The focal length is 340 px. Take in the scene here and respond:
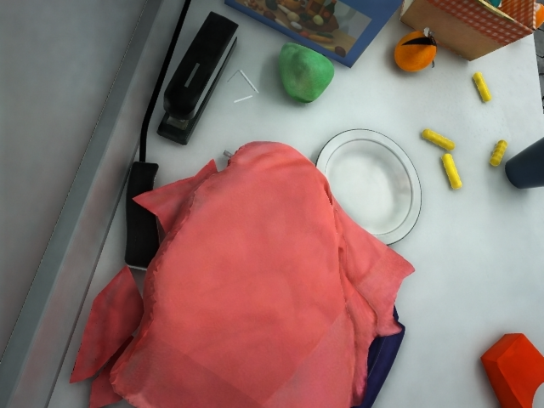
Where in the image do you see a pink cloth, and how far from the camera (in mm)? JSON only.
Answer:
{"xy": [245, 246], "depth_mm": 303}

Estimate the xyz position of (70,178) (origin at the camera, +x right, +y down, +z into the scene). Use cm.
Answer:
(-14.2, -1.8, 24.2)

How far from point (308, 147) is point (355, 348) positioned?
24.0 centimetres

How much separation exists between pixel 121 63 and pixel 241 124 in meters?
0.160

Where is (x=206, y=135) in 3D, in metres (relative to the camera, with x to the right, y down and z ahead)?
(-0.077, -0.080, 0.398)

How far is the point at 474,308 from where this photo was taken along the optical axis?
0.444 metres

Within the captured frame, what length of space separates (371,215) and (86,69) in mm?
341

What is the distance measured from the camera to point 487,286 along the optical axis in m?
0.461

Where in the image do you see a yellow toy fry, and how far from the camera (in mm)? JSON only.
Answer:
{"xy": [429, 133], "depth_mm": 494}

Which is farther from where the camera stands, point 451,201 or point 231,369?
point 451,201

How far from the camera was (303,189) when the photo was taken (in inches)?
12.89

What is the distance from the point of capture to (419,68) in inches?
19.93

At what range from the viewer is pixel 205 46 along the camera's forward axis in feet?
1.221

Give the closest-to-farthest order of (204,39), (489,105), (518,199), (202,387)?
(202,387) < (204,39) < (518,199) < (489,105)

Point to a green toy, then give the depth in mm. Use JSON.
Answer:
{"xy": [308, 85], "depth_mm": 411}

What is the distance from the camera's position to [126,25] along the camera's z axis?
0.271 m

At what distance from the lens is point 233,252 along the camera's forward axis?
0.297 m

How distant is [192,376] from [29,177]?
0.634 ft

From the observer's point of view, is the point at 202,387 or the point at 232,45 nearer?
the point at 202,387

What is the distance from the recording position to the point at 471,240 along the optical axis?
476 mm

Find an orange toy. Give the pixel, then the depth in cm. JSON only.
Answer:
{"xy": [419, 45], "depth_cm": 48.9}
